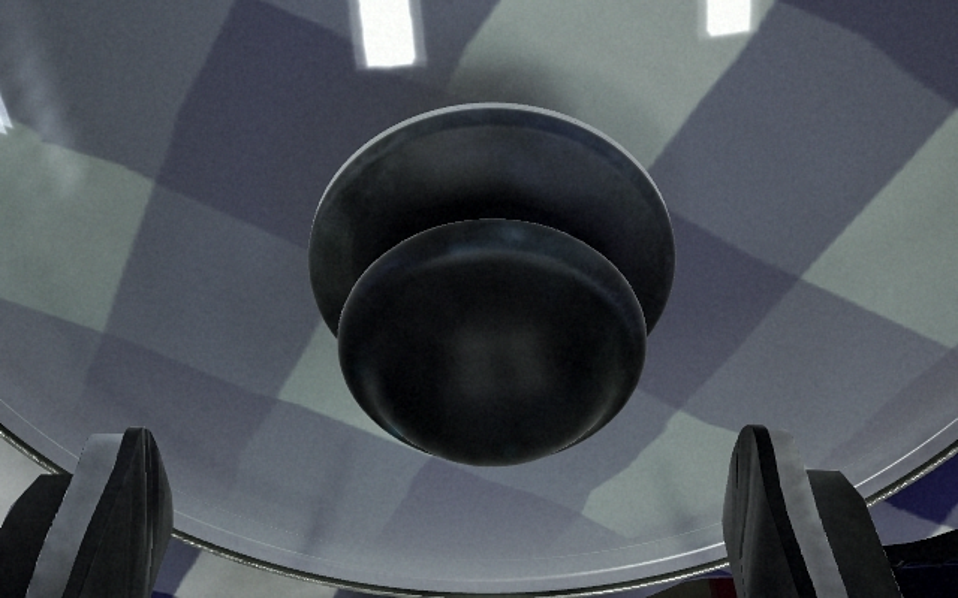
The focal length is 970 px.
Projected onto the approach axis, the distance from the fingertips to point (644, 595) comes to 5.6 centimetres.
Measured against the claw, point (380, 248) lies left.
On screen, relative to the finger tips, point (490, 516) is lower.
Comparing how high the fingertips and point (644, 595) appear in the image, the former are higher.
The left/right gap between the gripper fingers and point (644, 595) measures 5.0 centimetres right.
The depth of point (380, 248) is 15.0 centimetres.
